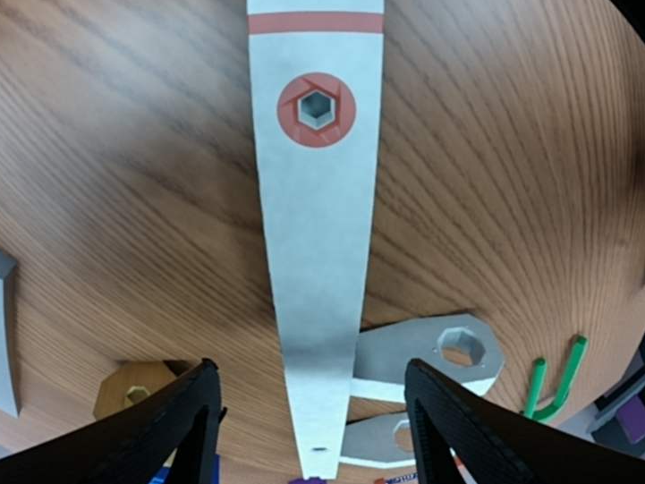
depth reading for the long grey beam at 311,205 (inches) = 2.7
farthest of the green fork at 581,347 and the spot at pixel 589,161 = green fork at 581,347
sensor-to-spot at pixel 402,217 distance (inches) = 4.1
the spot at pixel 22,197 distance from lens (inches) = 3.0
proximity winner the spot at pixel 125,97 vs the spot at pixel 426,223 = spot at pixel 125,97
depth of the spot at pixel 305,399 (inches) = 4.7
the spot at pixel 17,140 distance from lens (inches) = 2.6
